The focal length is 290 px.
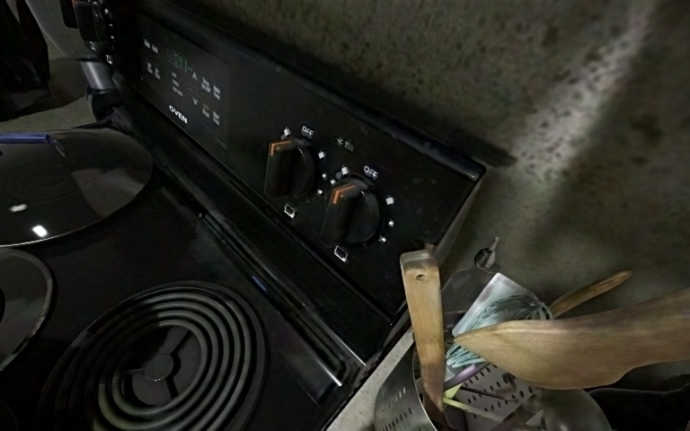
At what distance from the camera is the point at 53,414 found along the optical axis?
29.9cm

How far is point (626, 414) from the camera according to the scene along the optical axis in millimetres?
252

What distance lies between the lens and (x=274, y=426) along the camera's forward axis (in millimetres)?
314

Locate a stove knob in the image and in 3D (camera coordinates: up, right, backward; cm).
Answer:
(351, 215), at (0.0, 0.5, -22.3)

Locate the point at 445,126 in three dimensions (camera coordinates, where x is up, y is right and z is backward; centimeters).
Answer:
(8.7, 9.8, -28.4)

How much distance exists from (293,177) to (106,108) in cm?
68.9

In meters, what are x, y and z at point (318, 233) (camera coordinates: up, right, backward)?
(-0.018, -0.026, -0.285)

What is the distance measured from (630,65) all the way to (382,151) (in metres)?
0.16

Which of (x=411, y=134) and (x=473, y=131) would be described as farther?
(x=473, y=131)

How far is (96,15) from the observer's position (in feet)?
1.47

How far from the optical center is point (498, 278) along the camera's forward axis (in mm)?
256

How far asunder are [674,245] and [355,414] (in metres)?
0.35

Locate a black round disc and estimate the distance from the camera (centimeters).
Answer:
(56, 171), 45.6 centimeters

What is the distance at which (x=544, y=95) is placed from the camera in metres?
0.22

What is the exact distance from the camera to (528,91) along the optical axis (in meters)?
0.22

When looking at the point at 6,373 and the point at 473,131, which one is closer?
the point at 473,131

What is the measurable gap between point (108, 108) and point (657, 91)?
0.89m

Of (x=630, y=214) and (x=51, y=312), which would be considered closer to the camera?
(x=630, y=214)

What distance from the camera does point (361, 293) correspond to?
0.33 meters

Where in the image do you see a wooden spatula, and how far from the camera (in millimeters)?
(571, 352), 120 millimeters
